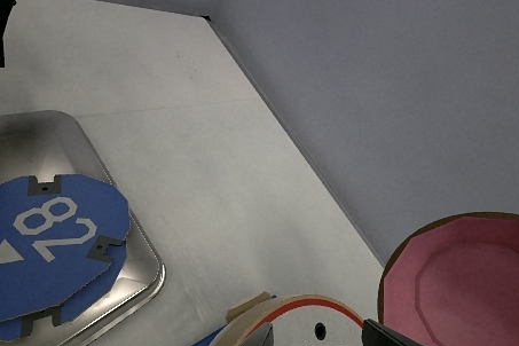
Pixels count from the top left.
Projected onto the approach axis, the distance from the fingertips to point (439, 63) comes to 31.3 centimetres.
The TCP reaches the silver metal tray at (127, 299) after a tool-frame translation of 16.2 centimetres to the left, 9.4 centimetres down and 8.9 centimetres forward.
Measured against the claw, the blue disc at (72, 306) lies left.
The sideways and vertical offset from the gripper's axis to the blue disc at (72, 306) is 18.8 centimetres to the left and 7.7 centimetres down.
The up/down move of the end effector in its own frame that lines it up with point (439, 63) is 11.6 centimetres up.
